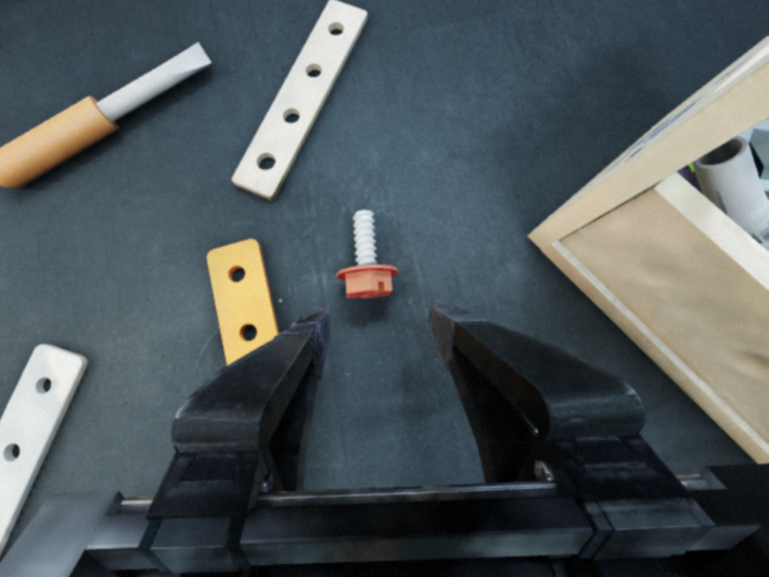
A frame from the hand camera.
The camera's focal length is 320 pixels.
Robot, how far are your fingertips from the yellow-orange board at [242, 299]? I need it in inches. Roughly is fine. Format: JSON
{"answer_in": 3}

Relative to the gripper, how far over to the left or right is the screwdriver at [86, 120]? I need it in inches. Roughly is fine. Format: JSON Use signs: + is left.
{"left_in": 7}

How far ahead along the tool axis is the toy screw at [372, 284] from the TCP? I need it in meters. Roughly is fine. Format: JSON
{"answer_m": 0.02}

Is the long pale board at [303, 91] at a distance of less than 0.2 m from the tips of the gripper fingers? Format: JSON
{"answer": true}

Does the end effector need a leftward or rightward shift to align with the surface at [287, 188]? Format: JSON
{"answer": "left"}

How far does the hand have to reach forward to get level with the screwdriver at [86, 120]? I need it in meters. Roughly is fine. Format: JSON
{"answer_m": 0.11}

